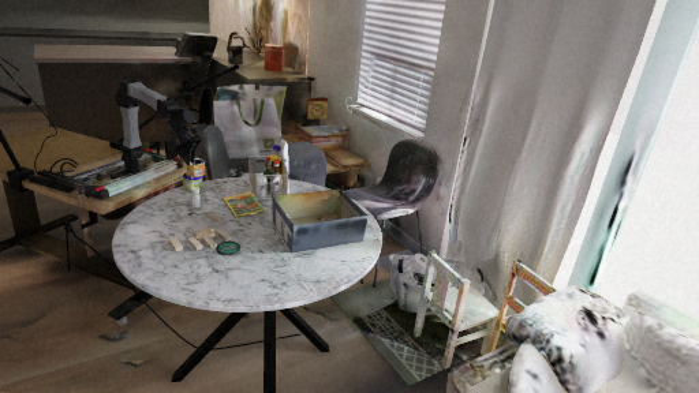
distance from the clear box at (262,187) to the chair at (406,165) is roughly 1.23m
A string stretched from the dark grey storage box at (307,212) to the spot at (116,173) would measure 0.99m.
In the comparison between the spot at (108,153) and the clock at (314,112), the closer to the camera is the spot at (108,153).
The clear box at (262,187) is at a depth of 2.03m.
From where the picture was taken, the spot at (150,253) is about 1.59m away.
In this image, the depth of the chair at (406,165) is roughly 2.98m.
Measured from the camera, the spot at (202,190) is 2.09m away.
